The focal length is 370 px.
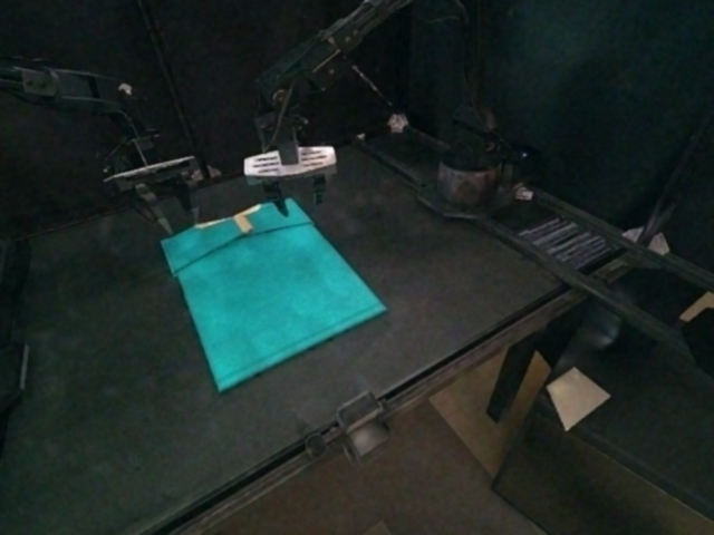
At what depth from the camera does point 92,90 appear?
564mm

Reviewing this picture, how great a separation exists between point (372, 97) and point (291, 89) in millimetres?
654

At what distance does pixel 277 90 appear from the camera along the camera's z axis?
1.652ft

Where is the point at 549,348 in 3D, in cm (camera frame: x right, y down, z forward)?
(54.6, 22.9, 106.2)

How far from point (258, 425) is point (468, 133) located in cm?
63.4

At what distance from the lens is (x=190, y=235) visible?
777 millimetres

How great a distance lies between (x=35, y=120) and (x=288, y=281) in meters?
0.60

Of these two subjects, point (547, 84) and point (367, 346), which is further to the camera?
point (547, 84)

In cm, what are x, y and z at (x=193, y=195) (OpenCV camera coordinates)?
(-29.8, -13.1, 68.3)

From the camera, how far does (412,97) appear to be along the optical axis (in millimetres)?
1091

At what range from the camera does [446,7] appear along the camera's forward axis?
856mm

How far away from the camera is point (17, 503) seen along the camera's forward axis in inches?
16.50

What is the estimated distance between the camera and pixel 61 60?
0.71 m

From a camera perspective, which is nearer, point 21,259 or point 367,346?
point 367,346

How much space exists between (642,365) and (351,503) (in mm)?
825

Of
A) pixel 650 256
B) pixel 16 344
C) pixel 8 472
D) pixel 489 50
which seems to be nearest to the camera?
pixel 8 472

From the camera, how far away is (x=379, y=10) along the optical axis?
0.51 m
